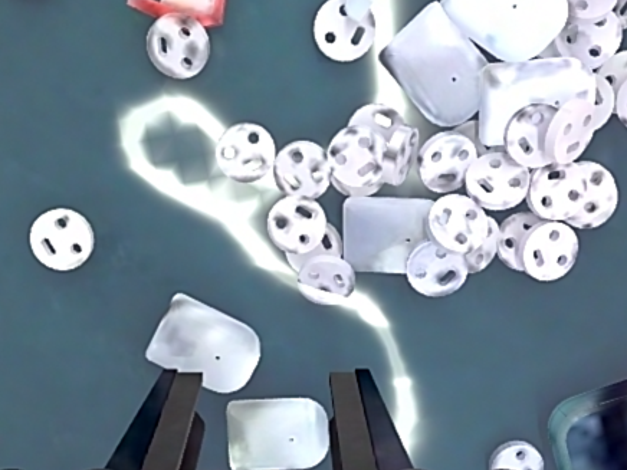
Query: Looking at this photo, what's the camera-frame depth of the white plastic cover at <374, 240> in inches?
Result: 8.5 inches
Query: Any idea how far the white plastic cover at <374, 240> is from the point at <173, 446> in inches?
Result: 3.4 inches
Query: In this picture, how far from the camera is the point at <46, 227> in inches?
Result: 8.2 inches
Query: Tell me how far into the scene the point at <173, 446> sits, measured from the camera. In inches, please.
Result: 6.5 inches
